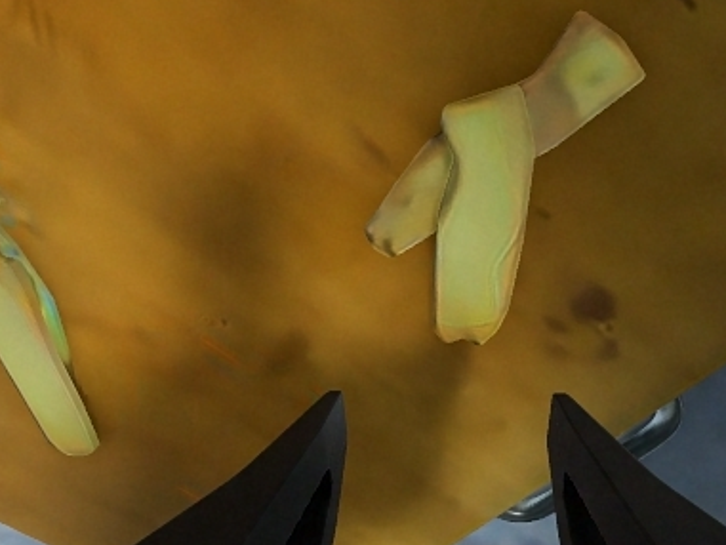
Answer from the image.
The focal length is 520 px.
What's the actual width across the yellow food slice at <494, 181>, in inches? 1 inch
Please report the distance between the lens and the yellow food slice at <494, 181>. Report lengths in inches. 5 inches
